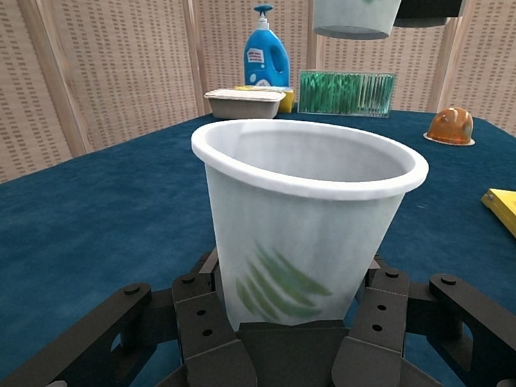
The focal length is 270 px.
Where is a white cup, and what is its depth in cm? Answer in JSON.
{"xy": [289, 202], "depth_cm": 6.1}
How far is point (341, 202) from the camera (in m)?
0.061
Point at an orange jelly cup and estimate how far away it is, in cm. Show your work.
Position in the image: (451, 125)
Edge pixels: (449, 108), (449, 143)
Span in the image = 143 - 108 = 35 px
True span ~ 6.8 cm
Distance = focal length * true span / span in the image = 270 * 6.8 / 35 = 52.5 cm
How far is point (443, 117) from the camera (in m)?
0.503
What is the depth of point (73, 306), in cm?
16.5
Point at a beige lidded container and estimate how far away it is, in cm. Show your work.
Position in the image: (230, 92)
Edge pixels: (205, 93), (284, 96)
Span in the image = sqrt((284 - 205)**2 + (96 - 93)**2) = 79 px
True span ~ 18.5 cm
Distance = focal length * true span / span in the image = 270 * 18.5 / 79 = 63.2 cm
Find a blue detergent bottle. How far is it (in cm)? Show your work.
Position in the image: (271, 58)
Edge pixels: (245, 46), (283, 46)
Span in the image = 283 - 245 = 38 px
True span ~ 11.1 cm
Distance = focal length * true span / span in the image = 270 * 11.1 / 38 = 78.9 cm
